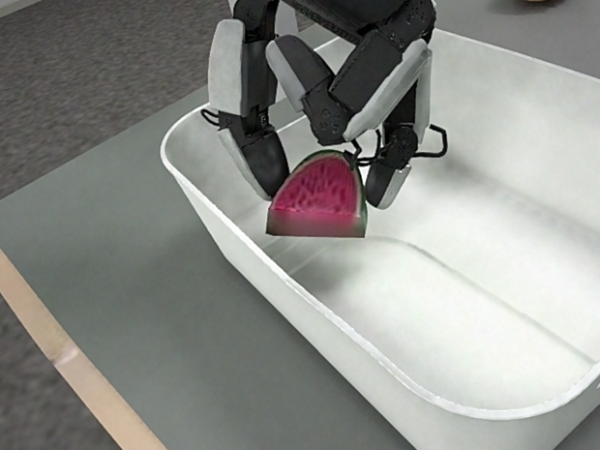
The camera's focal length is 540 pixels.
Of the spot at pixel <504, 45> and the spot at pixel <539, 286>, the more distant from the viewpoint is the spot at pixel <504, 45>.
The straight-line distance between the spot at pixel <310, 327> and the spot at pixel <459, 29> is 0.438 m.
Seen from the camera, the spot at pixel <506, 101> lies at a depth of 0.359 m.
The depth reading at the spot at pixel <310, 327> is 0.276 m.
